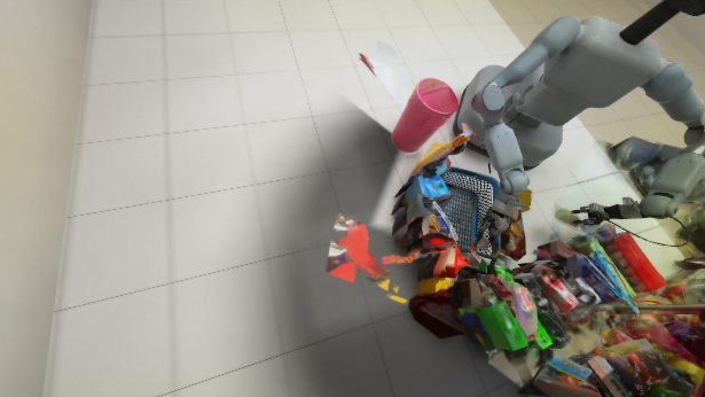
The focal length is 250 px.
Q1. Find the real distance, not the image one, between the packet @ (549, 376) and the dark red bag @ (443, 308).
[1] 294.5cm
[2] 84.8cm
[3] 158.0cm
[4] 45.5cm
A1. 4

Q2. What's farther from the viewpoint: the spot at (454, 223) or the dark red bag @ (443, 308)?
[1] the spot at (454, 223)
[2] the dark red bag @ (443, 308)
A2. 1

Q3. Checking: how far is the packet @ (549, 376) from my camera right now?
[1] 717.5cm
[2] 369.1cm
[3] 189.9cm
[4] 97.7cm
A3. 4

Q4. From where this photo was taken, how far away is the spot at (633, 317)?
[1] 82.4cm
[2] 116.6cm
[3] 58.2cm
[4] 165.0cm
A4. 2

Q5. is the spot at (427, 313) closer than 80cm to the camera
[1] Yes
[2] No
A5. 2

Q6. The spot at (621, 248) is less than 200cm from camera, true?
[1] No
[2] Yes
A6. 2

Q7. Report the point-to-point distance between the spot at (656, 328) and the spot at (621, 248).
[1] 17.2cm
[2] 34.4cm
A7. 2

